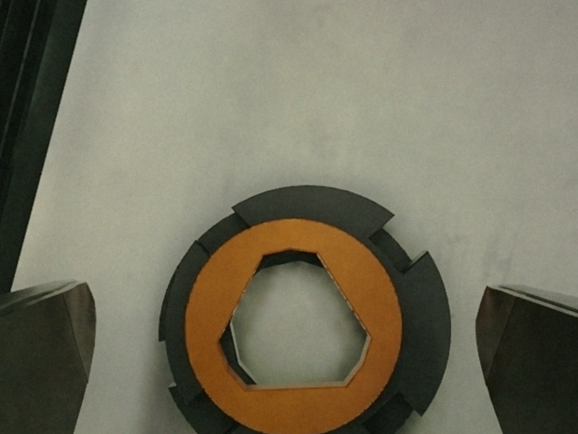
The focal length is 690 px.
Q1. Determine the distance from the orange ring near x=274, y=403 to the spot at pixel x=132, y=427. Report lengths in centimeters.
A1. 4.1 cm.

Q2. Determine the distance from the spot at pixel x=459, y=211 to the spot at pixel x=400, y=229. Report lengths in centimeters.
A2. 1.5 cm.

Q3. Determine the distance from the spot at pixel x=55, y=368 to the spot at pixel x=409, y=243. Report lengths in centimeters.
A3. 9.5 cm.

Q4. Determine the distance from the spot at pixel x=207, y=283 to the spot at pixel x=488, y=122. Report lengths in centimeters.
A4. 8.1 cm.

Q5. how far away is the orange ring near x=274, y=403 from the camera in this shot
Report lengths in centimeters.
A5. 15.2 cm.

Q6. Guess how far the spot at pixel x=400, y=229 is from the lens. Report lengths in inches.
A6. 6.8 in.

